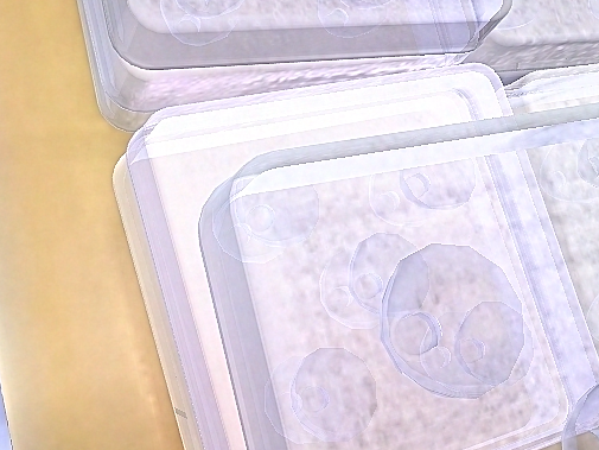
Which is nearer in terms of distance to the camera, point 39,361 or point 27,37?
point 39,361

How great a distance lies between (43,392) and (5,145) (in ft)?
0.20

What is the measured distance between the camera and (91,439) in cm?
21.0

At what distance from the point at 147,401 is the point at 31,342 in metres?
0.03

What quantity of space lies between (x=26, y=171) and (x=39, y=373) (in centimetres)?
5.1

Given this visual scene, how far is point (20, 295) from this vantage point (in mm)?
213

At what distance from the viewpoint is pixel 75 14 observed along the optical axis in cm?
23.8

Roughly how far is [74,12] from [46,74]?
0.066 ft

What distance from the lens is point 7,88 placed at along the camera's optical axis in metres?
0.23

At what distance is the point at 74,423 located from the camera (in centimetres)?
20.9

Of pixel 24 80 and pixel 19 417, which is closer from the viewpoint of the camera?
pixel 19 417

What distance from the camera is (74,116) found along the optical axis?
0.754 feet

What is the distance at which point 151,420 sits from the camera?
0.707 feet

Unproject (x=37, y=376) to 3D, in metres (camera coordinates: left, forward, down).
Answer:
(0.062, 0.209, 0.036)

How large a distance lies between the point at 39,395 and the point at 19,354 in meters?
0.01

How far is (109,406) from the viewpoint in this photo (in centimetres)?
21.3

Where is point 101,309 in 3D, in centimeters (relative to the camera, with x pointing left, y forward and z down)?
(4.9, 21.9, 2.1)

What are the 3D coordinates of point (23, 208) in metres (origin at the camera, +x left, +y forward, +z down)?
(0.069, 0.219, -0.004)

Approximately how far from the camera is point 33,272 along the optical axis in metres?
0.22

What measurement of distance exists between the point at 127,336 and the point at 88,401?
18mm
